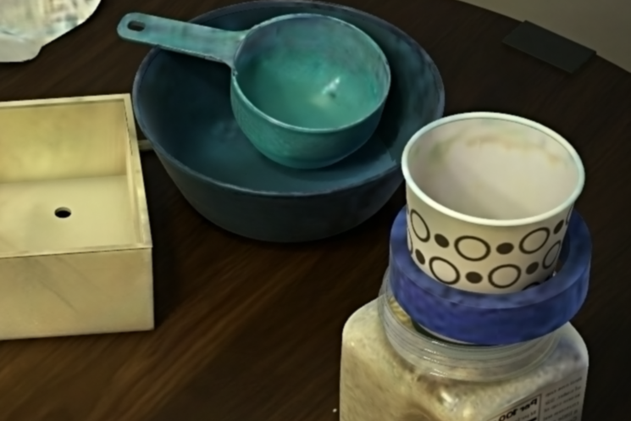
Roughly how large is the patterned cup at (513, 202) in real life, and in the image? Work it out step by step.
Physical size ≈ 8.0 cm
Opposite edges: (406, 202), (574, 202)
Size in pixels = 574 − 406 = 168 px
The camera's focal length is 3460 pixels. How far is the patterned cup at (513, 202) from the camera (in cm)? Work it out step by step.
Distance = focal length × physical size / size in pixels = 3460 × 8.0 / 168 = 164.8 cm
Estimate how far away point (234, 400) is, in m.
1.85
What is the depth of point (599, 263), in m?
1.93
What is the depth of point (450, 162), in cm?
169.6
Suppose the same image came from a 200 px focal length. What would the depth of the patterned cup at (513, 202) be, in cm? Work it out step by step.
Distance = focal length × physical size / size in pixels = 200 × 8.0 / 168 = 9.5 cm
